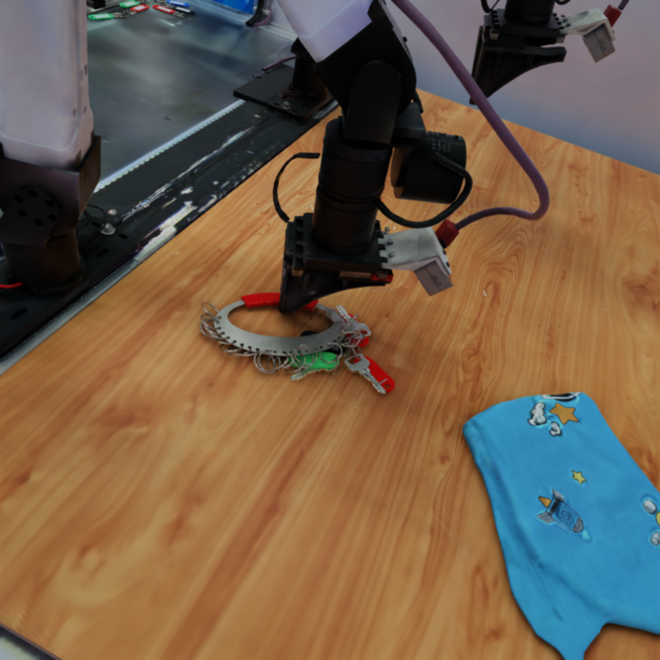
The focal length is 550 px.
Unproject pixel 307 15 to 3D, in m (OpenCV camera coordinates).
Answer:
(-0.014, -0.204, 0.354)

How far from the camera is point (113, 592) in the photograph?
1.190ft

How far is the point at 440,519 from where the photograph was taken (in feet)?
1.462

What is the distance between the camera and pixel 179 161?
0.742 metres

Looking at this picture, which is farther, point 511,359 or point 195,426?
point 511,359

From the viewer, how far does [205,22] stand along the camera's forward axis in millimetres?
1143

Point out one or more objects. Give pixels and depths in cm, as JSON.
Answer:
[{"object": "keyring", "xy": [272, 346], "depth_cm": 53.1}]

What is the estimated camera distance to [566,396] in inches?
21.57

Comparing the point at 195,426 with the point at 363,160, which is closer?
the point at 363,160

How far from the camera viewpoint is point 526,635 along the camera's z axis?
0.393 meters

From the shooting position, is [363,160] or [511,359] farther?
[511,359]

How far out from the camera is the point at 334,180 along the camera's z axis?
44.7 centimetres

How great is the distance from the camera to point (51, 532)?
382 millimetres

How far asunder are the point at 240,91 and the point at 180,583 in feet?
2.596

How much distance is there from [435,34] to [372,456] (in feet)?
1.063

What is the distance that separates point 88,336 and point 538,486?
0.423 m

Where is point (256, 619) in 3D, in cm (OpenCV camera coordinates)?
(-4.9, 19.5, 36.7)

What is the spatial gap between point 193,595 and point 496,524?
0.242m
